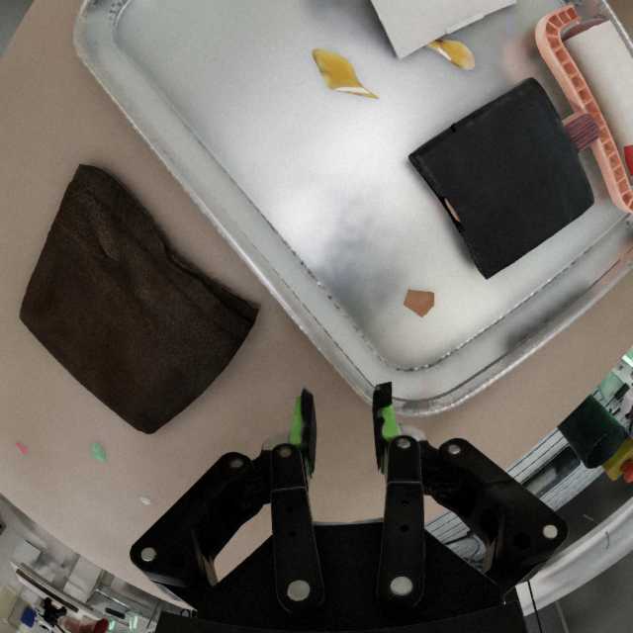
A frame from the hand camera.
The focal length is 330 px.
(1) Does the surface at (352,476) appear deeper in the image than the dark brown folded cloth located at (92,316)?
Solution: yes
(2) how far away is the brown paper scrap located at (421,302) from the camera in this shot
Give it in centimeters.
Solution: Estimated at 18.8 centimeters.
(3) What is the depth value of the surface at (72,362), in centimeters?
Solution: 21.1 centimeters.
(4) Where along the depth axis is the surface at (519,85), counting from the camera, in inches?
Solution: I'd estimate 4.6 inches.
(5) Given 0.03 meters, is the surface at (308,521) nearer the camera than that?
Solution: no
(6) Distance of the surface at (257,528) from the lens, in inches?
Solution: I'd say 11.6 inches.
